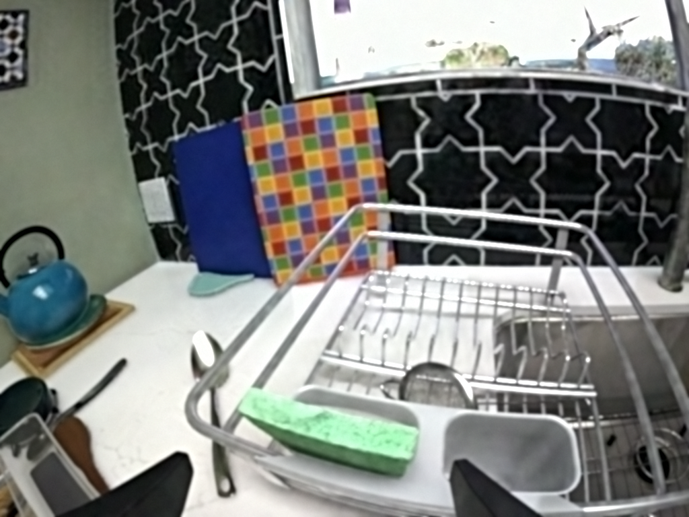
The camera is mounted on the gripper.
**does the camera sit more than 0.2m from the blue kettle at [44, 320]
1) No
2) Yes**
2)

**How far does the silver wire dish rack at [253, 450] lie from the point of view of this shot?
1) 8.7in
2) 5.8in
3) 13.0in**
2)

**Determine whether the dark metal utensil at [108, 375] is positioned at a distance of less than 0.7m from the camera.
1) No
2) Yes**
2)

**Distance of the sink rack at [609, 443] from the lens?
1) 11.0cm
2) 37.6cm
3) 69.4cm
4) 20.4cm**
2)

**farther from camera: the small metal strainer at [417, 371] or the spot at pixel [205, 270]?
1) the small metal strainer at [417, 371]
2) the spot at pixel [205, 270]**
2)

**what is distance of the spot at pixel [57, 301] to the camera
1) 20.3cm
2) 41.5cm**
2)

